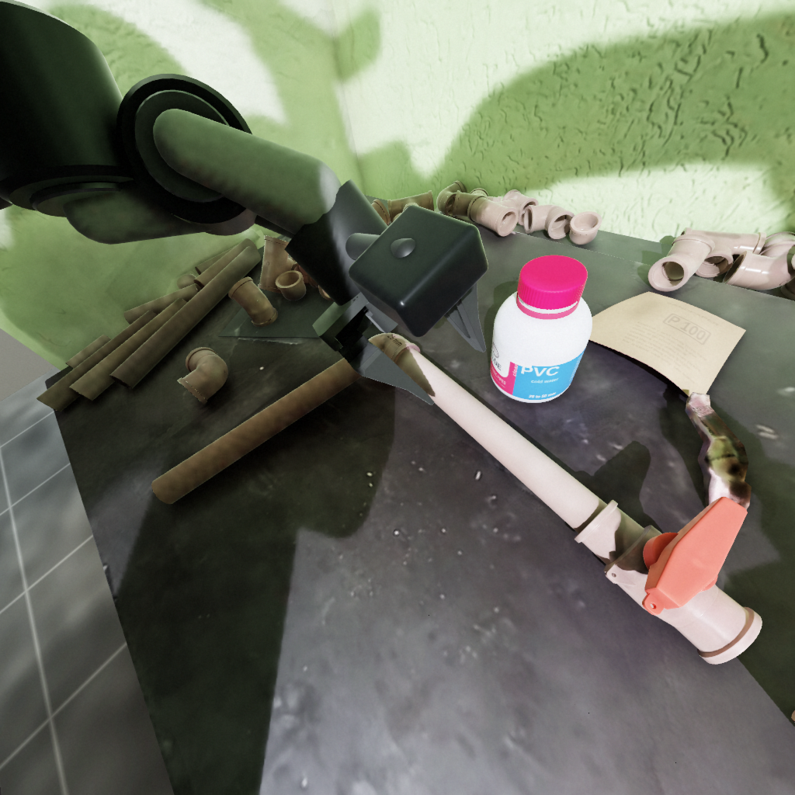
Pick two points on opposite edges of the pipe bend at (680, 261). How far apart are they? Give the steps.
Physical span ≈ 3.3 cm
Edges: (669, 252), (694, 273)
Apparent span = sqrt((694 - 669)^2 + (273 - 252)^2) = 33 px
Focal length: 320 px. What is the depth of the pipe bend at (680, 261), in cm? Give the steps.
Distance = focal length * physical span / apparent span = 320 * 3.3 / 33 = 32.0 cm
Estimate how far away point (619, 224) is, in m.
0.428
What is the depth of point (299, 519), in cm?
26.2
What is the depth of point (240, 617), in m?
0.228
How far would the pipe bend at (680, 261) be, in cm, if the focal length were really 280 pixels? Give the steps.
Distance = focal length * physical span / apparent span = 280 * 3.3 / 33 = 28.0 cm
